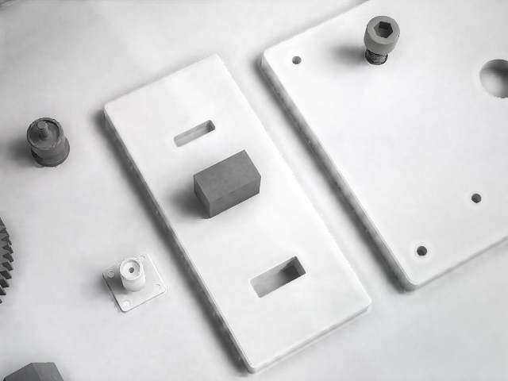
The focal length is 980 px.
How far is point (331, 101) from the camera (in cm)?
37.8
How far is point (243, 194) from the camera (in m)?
0.353
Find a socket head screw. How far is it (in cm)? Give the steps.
Location: (380, 43)
Endpoints: (364, 35), (395, 45)
Size in pixels = √((395 - 364)² + (45 - 35)²) = 33 px
Physical size ≈ 1.3 cm
Distance from the camera = focal length · physical size / size in pixels = 980 · 1.3 / 33 = 38.6 cm
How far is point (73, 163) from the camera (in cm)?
37.3
